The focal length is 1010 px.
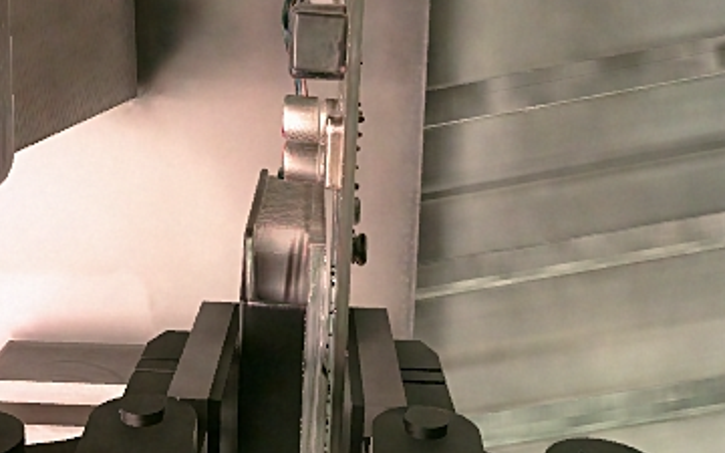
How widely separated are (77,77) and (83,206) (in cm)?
6.6

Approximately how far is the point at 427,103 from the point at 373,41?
2.9 centimetres

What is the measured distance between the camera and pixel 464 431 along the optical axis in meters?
0.113

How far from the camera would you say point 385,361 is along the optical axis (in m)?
0.133

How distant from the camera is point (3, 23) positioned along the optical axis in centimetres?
9.6

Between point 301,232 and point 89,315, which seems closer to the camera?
point 301,232

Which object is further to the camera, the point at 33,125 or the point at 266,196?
the point at 266,196

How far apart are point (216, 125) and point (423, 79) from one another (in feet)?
0.154

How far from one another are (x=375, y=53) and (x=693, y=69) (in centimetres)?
7.9

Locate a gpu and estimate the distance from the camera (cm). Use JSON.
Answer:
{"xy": [291, 290], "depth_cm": 14.2}

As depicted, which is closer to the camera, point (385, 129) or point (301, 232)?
point (301, 232)

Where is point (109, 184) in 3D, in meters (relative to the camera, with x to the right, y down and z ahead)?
(-0.057, -0.010, 0.225)

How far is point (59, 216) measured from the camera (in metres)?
0.226

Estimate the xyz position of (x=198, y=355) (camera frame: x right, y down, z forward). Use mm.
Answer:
(-22, 17, 131)

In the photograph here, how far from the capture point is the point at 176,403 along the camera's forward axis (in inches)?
4.54

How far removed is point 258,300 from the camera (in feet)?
0.451

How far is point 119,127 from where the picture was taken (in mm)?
222

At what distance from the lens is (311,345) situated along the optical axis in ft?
0.461
